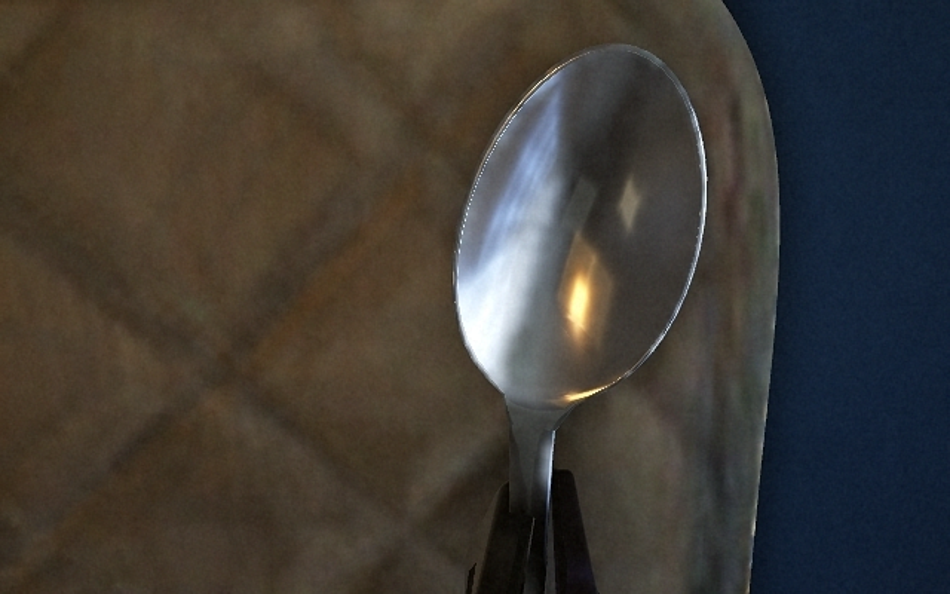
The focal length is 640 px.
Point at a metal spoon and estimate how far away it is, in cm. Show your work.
Location: (563, 164)
Edges: (451, 258), (651, 353)
Size in the image = √((651 − 451)² + (353 − 258)²) = 221 px
Real size ≈ 3.3 cm
Distance from the camera = focal length × real size / size in the image = 640 × 3.3 / 221 = 9.6 cm
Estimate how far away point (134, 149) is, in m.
0.107
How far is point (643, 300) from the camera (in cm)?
9.4
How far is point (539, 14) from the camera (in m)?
0.103
